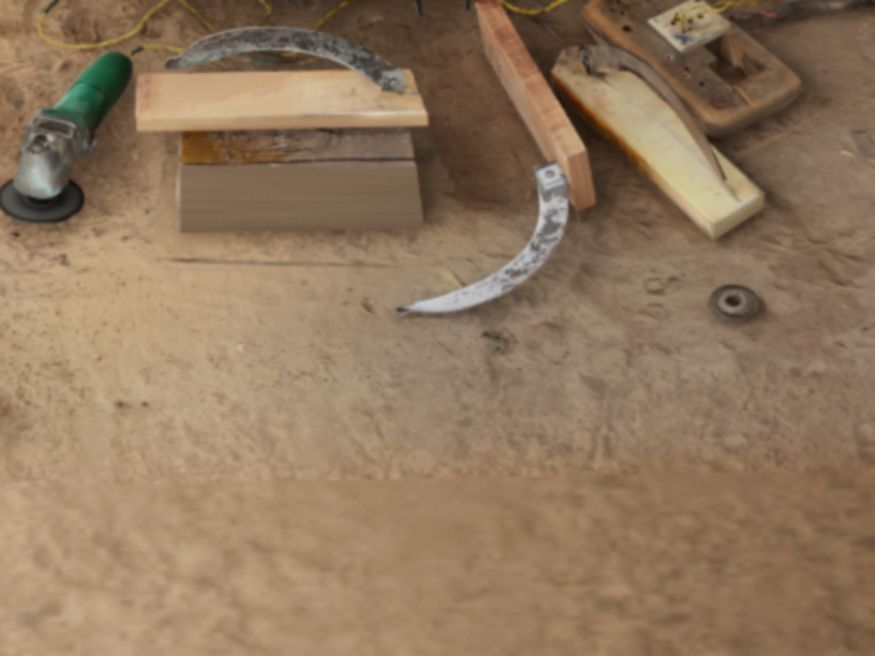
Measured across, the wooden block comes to 12 cm.
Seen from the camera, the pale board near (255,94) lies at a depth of 444 cm.
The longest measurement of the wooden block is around 29 cm.
